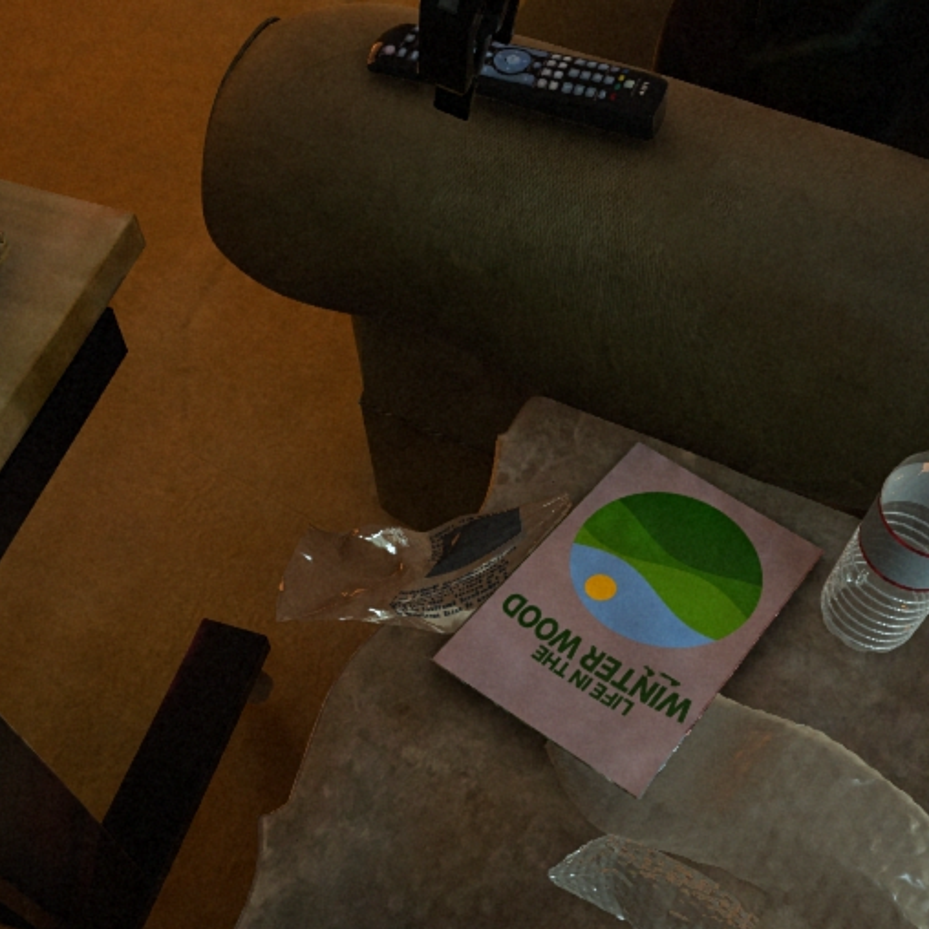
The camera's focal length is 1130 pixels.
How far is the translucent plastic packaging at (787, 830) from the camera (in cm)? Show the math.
Actual span ≈ 9.4 cm
Opposite edges: (755, 884), (839, 743)
Span in pixels = √((839 − 755)² + (884 − 743)²) = 164 px
Depth = focal length × actual span / span in pixels = 1130 × 9.4 / 164 = 64.8 cm
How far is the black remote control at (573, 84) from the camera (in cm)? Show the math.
Actual span ≈ 4.5 cm
Opposite edges: (565, 120), (580, 58)
Span in pixels = √((580 − 565)² + (120 − 58)²) = 64 px
Depth = focal length × actual span / span in pixels = 1130 × 4.5 / 64 = 79.5 cm
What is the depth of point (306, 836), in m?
0.65
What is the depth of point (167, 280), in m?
1.58
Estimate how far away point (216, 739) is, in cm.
111.9
